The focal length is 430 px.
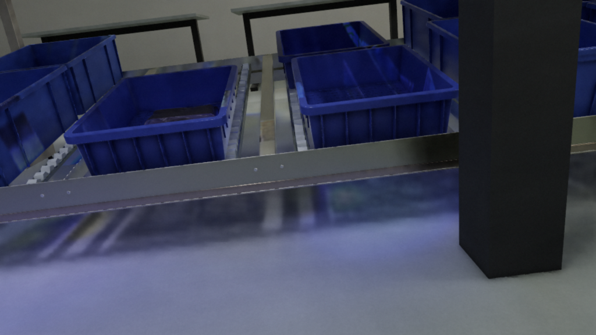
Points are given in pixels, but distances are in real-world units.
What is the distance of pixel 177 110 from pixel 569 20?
942mm

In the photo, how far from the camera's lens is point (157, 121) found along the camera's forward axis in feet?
3.797

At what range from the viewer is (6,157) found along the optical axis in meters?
1.049

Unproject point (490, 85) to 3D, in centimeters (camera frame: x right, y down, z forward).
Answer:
(31.9, -13.6, 72.1)

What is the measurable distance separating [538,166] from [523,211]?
0.280 ft

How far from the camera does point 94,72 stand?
1592mm

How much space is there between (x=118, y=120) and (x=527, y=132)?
3.424ft

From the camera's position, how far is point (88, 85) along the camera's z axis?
1.529m

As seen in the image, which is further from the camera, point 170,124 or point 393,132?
point 393,132

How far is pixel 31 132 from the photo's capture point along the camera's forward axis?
1.160m

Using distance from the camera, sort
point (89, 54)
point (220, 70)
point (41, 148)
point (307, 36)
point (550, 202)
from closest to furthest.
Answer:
1. point (550, 202)
2. point (41, 148)
3. point (220, 70)
4. point (89, 54)
5. point (307, 36)

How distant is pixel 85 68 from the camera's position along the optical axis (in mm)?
1514

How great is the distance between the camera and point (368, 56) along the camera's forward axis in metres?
1.382

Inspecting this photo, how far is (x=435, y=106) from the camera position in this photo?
1003 mm

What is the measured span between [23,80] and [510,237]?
143.5cm

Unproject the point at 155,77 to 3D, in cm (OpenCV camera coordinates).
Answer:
(-45.1, -28.6, 137.2)

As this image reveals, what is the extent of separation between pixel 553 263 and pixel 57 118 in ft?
4.384

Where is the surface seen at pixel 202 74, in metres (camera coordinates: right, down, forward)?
(-0.303, -0.296, 1.376)

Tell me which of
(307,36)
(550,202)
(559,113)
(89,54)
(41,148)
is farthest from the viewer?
(307,36)

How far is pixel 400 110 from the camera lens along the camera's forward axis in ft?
3.290

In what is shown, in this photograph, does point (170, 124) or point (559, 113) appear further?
point (170, 124)

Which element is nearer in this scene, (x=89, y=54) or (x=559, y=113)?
(x=559, y=113)

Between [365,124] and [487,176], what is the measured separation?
32.2 cm
